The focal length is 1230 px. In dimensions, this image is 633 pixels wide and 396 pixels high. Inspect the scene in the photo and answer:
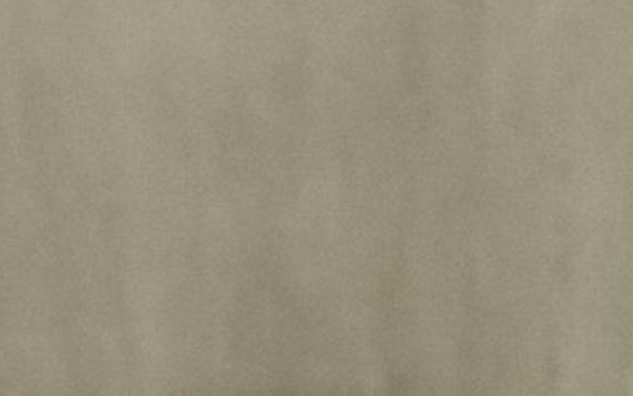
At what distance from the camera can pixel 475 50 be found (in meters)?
0.071

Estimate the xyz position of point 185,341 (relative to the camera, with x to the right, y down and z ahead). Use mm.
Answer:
(-8, 9, 78)

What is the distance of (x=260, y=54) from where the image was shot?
0.227ft

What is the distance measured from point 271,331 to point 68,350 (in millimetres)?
14

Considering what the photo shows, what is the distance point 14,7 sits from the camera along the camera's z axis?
0.070 metres

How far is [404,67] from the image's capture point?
0.232ft

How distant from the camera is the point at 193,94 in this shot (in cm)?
7.0

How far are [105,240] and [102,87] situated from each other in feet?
0.033

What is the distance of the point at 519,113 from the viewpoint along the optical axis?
7.4 cm

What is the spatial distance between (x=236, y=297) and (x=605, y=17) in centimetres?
2.8

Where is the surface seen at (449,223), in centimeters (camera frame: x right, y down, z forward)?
(0.8, 0.2, 7.6)

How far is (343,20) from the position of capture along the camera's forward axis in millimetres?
69

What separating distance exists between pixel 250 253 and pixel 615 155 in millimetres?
25

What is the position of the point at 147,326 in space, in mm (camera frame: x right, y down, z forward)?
(-11, 8, 78)

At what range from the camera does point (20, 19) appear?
0.231ft

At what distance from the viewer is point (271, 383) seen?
0.079m
